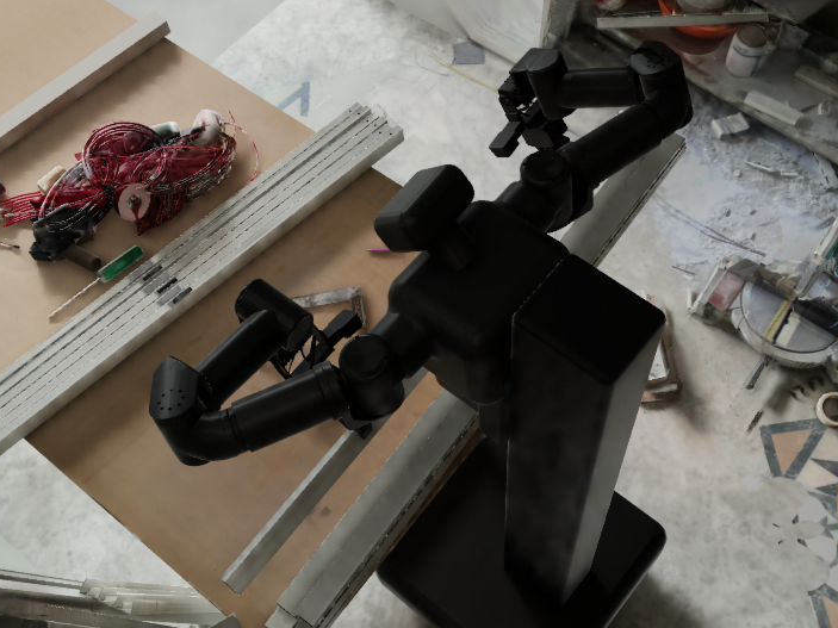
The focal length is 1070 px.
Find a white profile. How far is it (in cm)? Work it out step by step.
Pixel: (352, 445)
Opposite edges: (229, 587), (358, 434)
Apparent size = sqrt((358 - 229)^2 + (587 - 434)^2) = 200 px
Real size: about 36.0 cm
Distance from the camera = focal length * real size / apparent size = 1070 * 36.0 / 200 = 192.6 cm
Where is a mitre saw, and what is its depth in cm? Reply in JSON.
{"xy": [775, 298], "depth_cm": 324.7}
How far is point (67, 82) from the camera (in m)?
2.63
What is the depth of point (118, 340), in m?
2.26
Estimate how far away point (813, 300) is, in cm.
323.4
